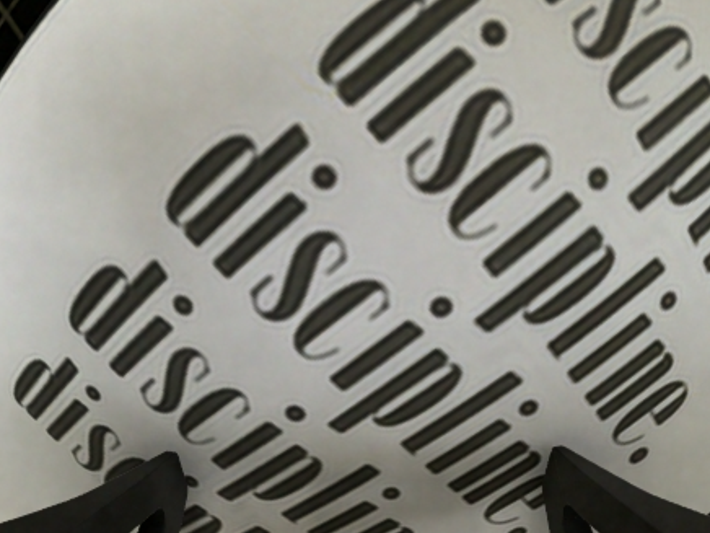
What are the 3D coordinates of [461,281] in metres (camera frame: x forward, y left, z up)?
(0.089, -0.020, -0.003)

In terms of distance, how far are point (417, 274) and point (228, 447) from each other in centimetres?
6.0

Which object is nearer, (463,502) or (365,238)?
(365,238)

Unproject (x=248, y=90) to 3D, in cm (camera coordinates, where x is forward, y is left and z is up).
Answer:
(7.8, 1.9, 3.0)

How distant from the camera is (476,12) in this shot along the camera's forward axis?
72 mm

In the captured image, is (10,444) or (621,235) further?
(10,444)

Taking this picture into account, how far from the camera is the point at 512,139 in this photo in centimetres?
7.9

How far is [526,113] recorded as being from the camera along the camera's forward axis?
0.077 meters

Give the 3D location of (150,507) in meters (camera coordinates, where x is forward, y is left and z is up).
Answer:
(0.090, 0.044, -0.052)

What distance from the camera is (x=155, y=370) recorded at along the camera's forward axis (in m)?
0.099

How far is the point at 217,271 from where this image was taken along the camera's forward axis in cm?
9.0

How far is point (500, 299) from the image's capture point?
0.294 ft

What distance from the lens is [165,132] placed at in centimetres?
8.1

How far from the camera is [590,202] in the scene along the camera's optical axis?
8.2cm

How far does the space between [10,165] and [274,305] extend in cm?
6.5

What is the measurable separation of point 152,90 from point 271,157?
2.6 centimetres

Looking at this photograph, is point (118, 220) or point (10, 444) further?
point (10, 444)

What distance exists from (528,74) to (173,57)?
0.062 meters

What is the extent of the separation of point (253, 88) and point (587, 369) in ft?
0.285

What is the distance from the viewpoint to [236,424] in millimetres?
102
